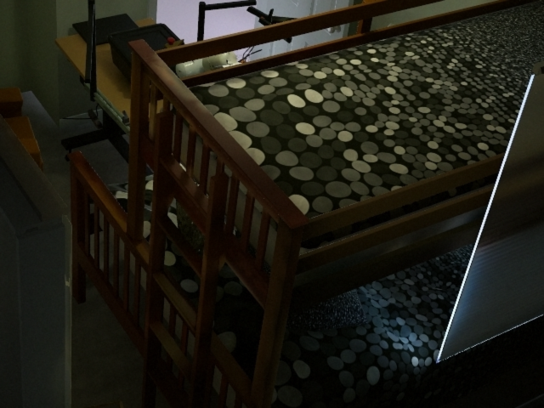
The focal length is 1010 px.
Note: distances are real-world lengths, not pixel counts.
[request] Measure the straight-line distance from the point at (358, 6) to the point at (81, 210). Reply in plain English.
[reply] Measured point to point, the point at (358, 6) and the point at (81, 210) are 1.62 meters apart.
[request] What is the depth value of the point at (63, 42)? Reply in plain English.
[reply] Measured from the camera, the point at (63, 42) is 5.62 meters away.
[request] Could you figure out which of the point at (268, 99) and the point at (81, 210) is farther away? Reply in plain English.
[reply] Of the two, the point at (268, 99) and the point at (81, 210), the farther is the point at (81, 210).
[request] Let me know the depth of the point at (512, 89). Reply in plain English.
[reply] From where the picture was taken, the point at (512, 89) is about 4.05 meters away.
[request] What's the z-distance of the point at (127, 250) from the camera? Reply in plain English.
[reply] Measured from the camera, the point at (127, 250) is 4.31 meters away.
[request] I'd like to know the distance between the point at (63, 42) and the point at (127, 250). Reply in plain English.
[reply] Measured point to point, the point at (63, 42) and the point at (127, 250) are 1.80 meters apart.
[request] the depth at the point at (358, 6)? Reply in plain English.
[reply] The camera sees the point at (358, 6) at a depth of 4.14 meters.
